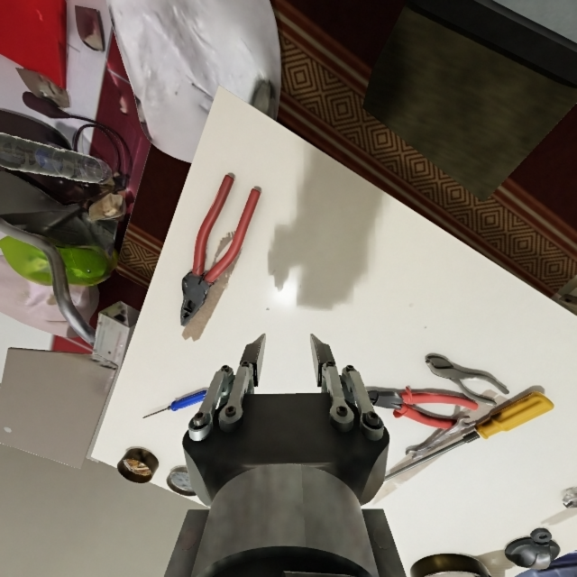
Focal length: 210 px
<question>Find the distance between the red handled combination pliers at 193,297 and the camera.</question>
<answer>Close to 26.3 cm.</answer>
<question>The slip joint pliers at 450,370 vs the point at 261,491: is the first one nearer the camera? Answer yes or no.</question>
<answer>no</answer>
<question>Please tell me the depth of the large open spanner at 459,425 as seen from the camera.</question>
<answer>28.9 cm or so.</answer>
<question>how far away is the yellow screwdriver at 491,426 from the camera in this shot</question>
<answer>The camera is 28.9 cm from the yellow screwdriver at 491,426.</answer>
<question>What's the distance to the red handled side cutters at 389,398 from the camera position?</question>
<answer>It's roughly 29.0 cm from the lens.</answer>
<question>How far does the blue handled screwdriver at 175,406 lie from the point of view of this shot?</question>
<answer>That's 32.7 cm.</answer>
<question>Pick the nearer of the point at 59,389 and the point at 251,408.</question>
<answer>The point at 251,408 is closer.</answer>
